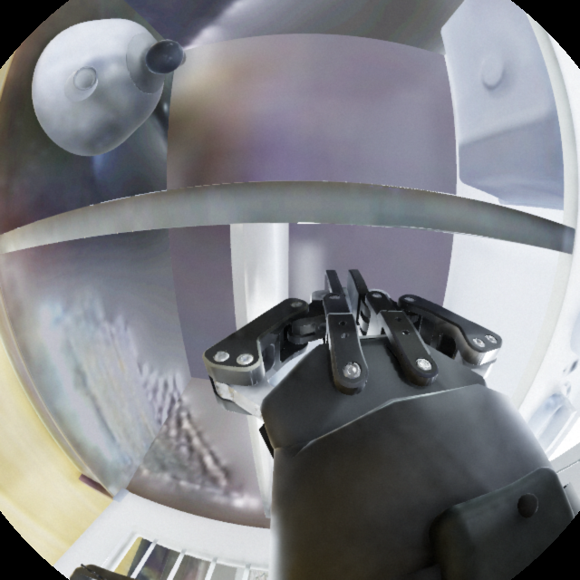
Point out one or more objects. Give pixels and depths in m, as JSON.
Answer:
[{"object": "grey kettle", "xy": [94, 123], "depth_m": 0.112}]

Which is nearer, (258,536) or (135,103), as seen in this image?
(135,103)

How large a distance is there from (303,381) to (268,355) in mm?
37

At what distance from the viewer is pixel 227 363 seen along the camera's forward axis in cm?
8.2

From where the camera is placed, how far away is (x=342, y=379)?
0.07 meters

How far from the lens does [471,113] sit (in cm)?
15.4

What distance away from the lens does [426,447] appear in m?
0.03

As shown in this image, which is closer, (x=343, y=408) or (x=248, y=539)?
(x=343, y=408)

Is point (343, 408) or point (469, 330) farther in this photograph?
point (469, 330)

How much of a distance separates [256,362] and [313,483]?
0.05m

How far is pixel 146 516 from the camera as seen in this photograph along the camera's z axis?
0.16 metres

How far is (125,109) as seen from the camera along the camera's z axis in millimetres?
121

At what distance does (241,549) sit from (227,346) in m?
0.23

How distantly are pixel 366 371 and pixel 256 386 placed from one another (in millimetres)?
38

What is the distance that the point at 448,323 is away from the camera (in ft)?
0.33

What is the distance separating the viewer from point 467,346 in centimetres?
8.4

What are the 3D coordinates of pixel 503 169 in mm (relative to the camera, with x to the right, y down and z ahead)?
(171, -96, 133)

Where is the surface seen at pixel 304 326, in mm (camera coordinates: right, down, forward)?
(7, 18, 122)
